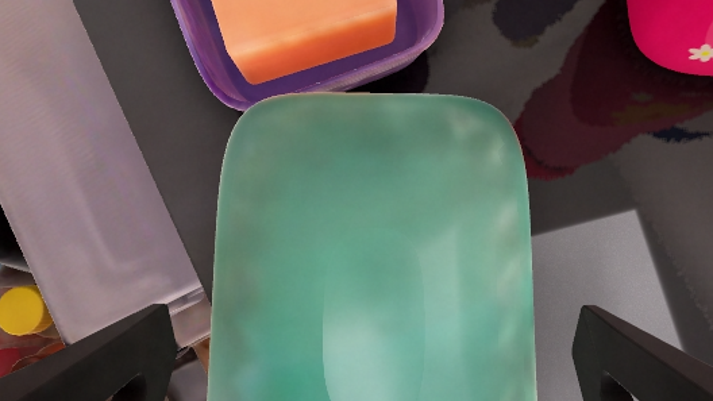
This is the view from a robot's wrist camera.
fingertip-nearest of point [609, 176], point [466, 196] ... Point [466, 196]
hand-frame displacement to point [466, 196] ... Right 20 mm, up 25 mm and forward 14 mm
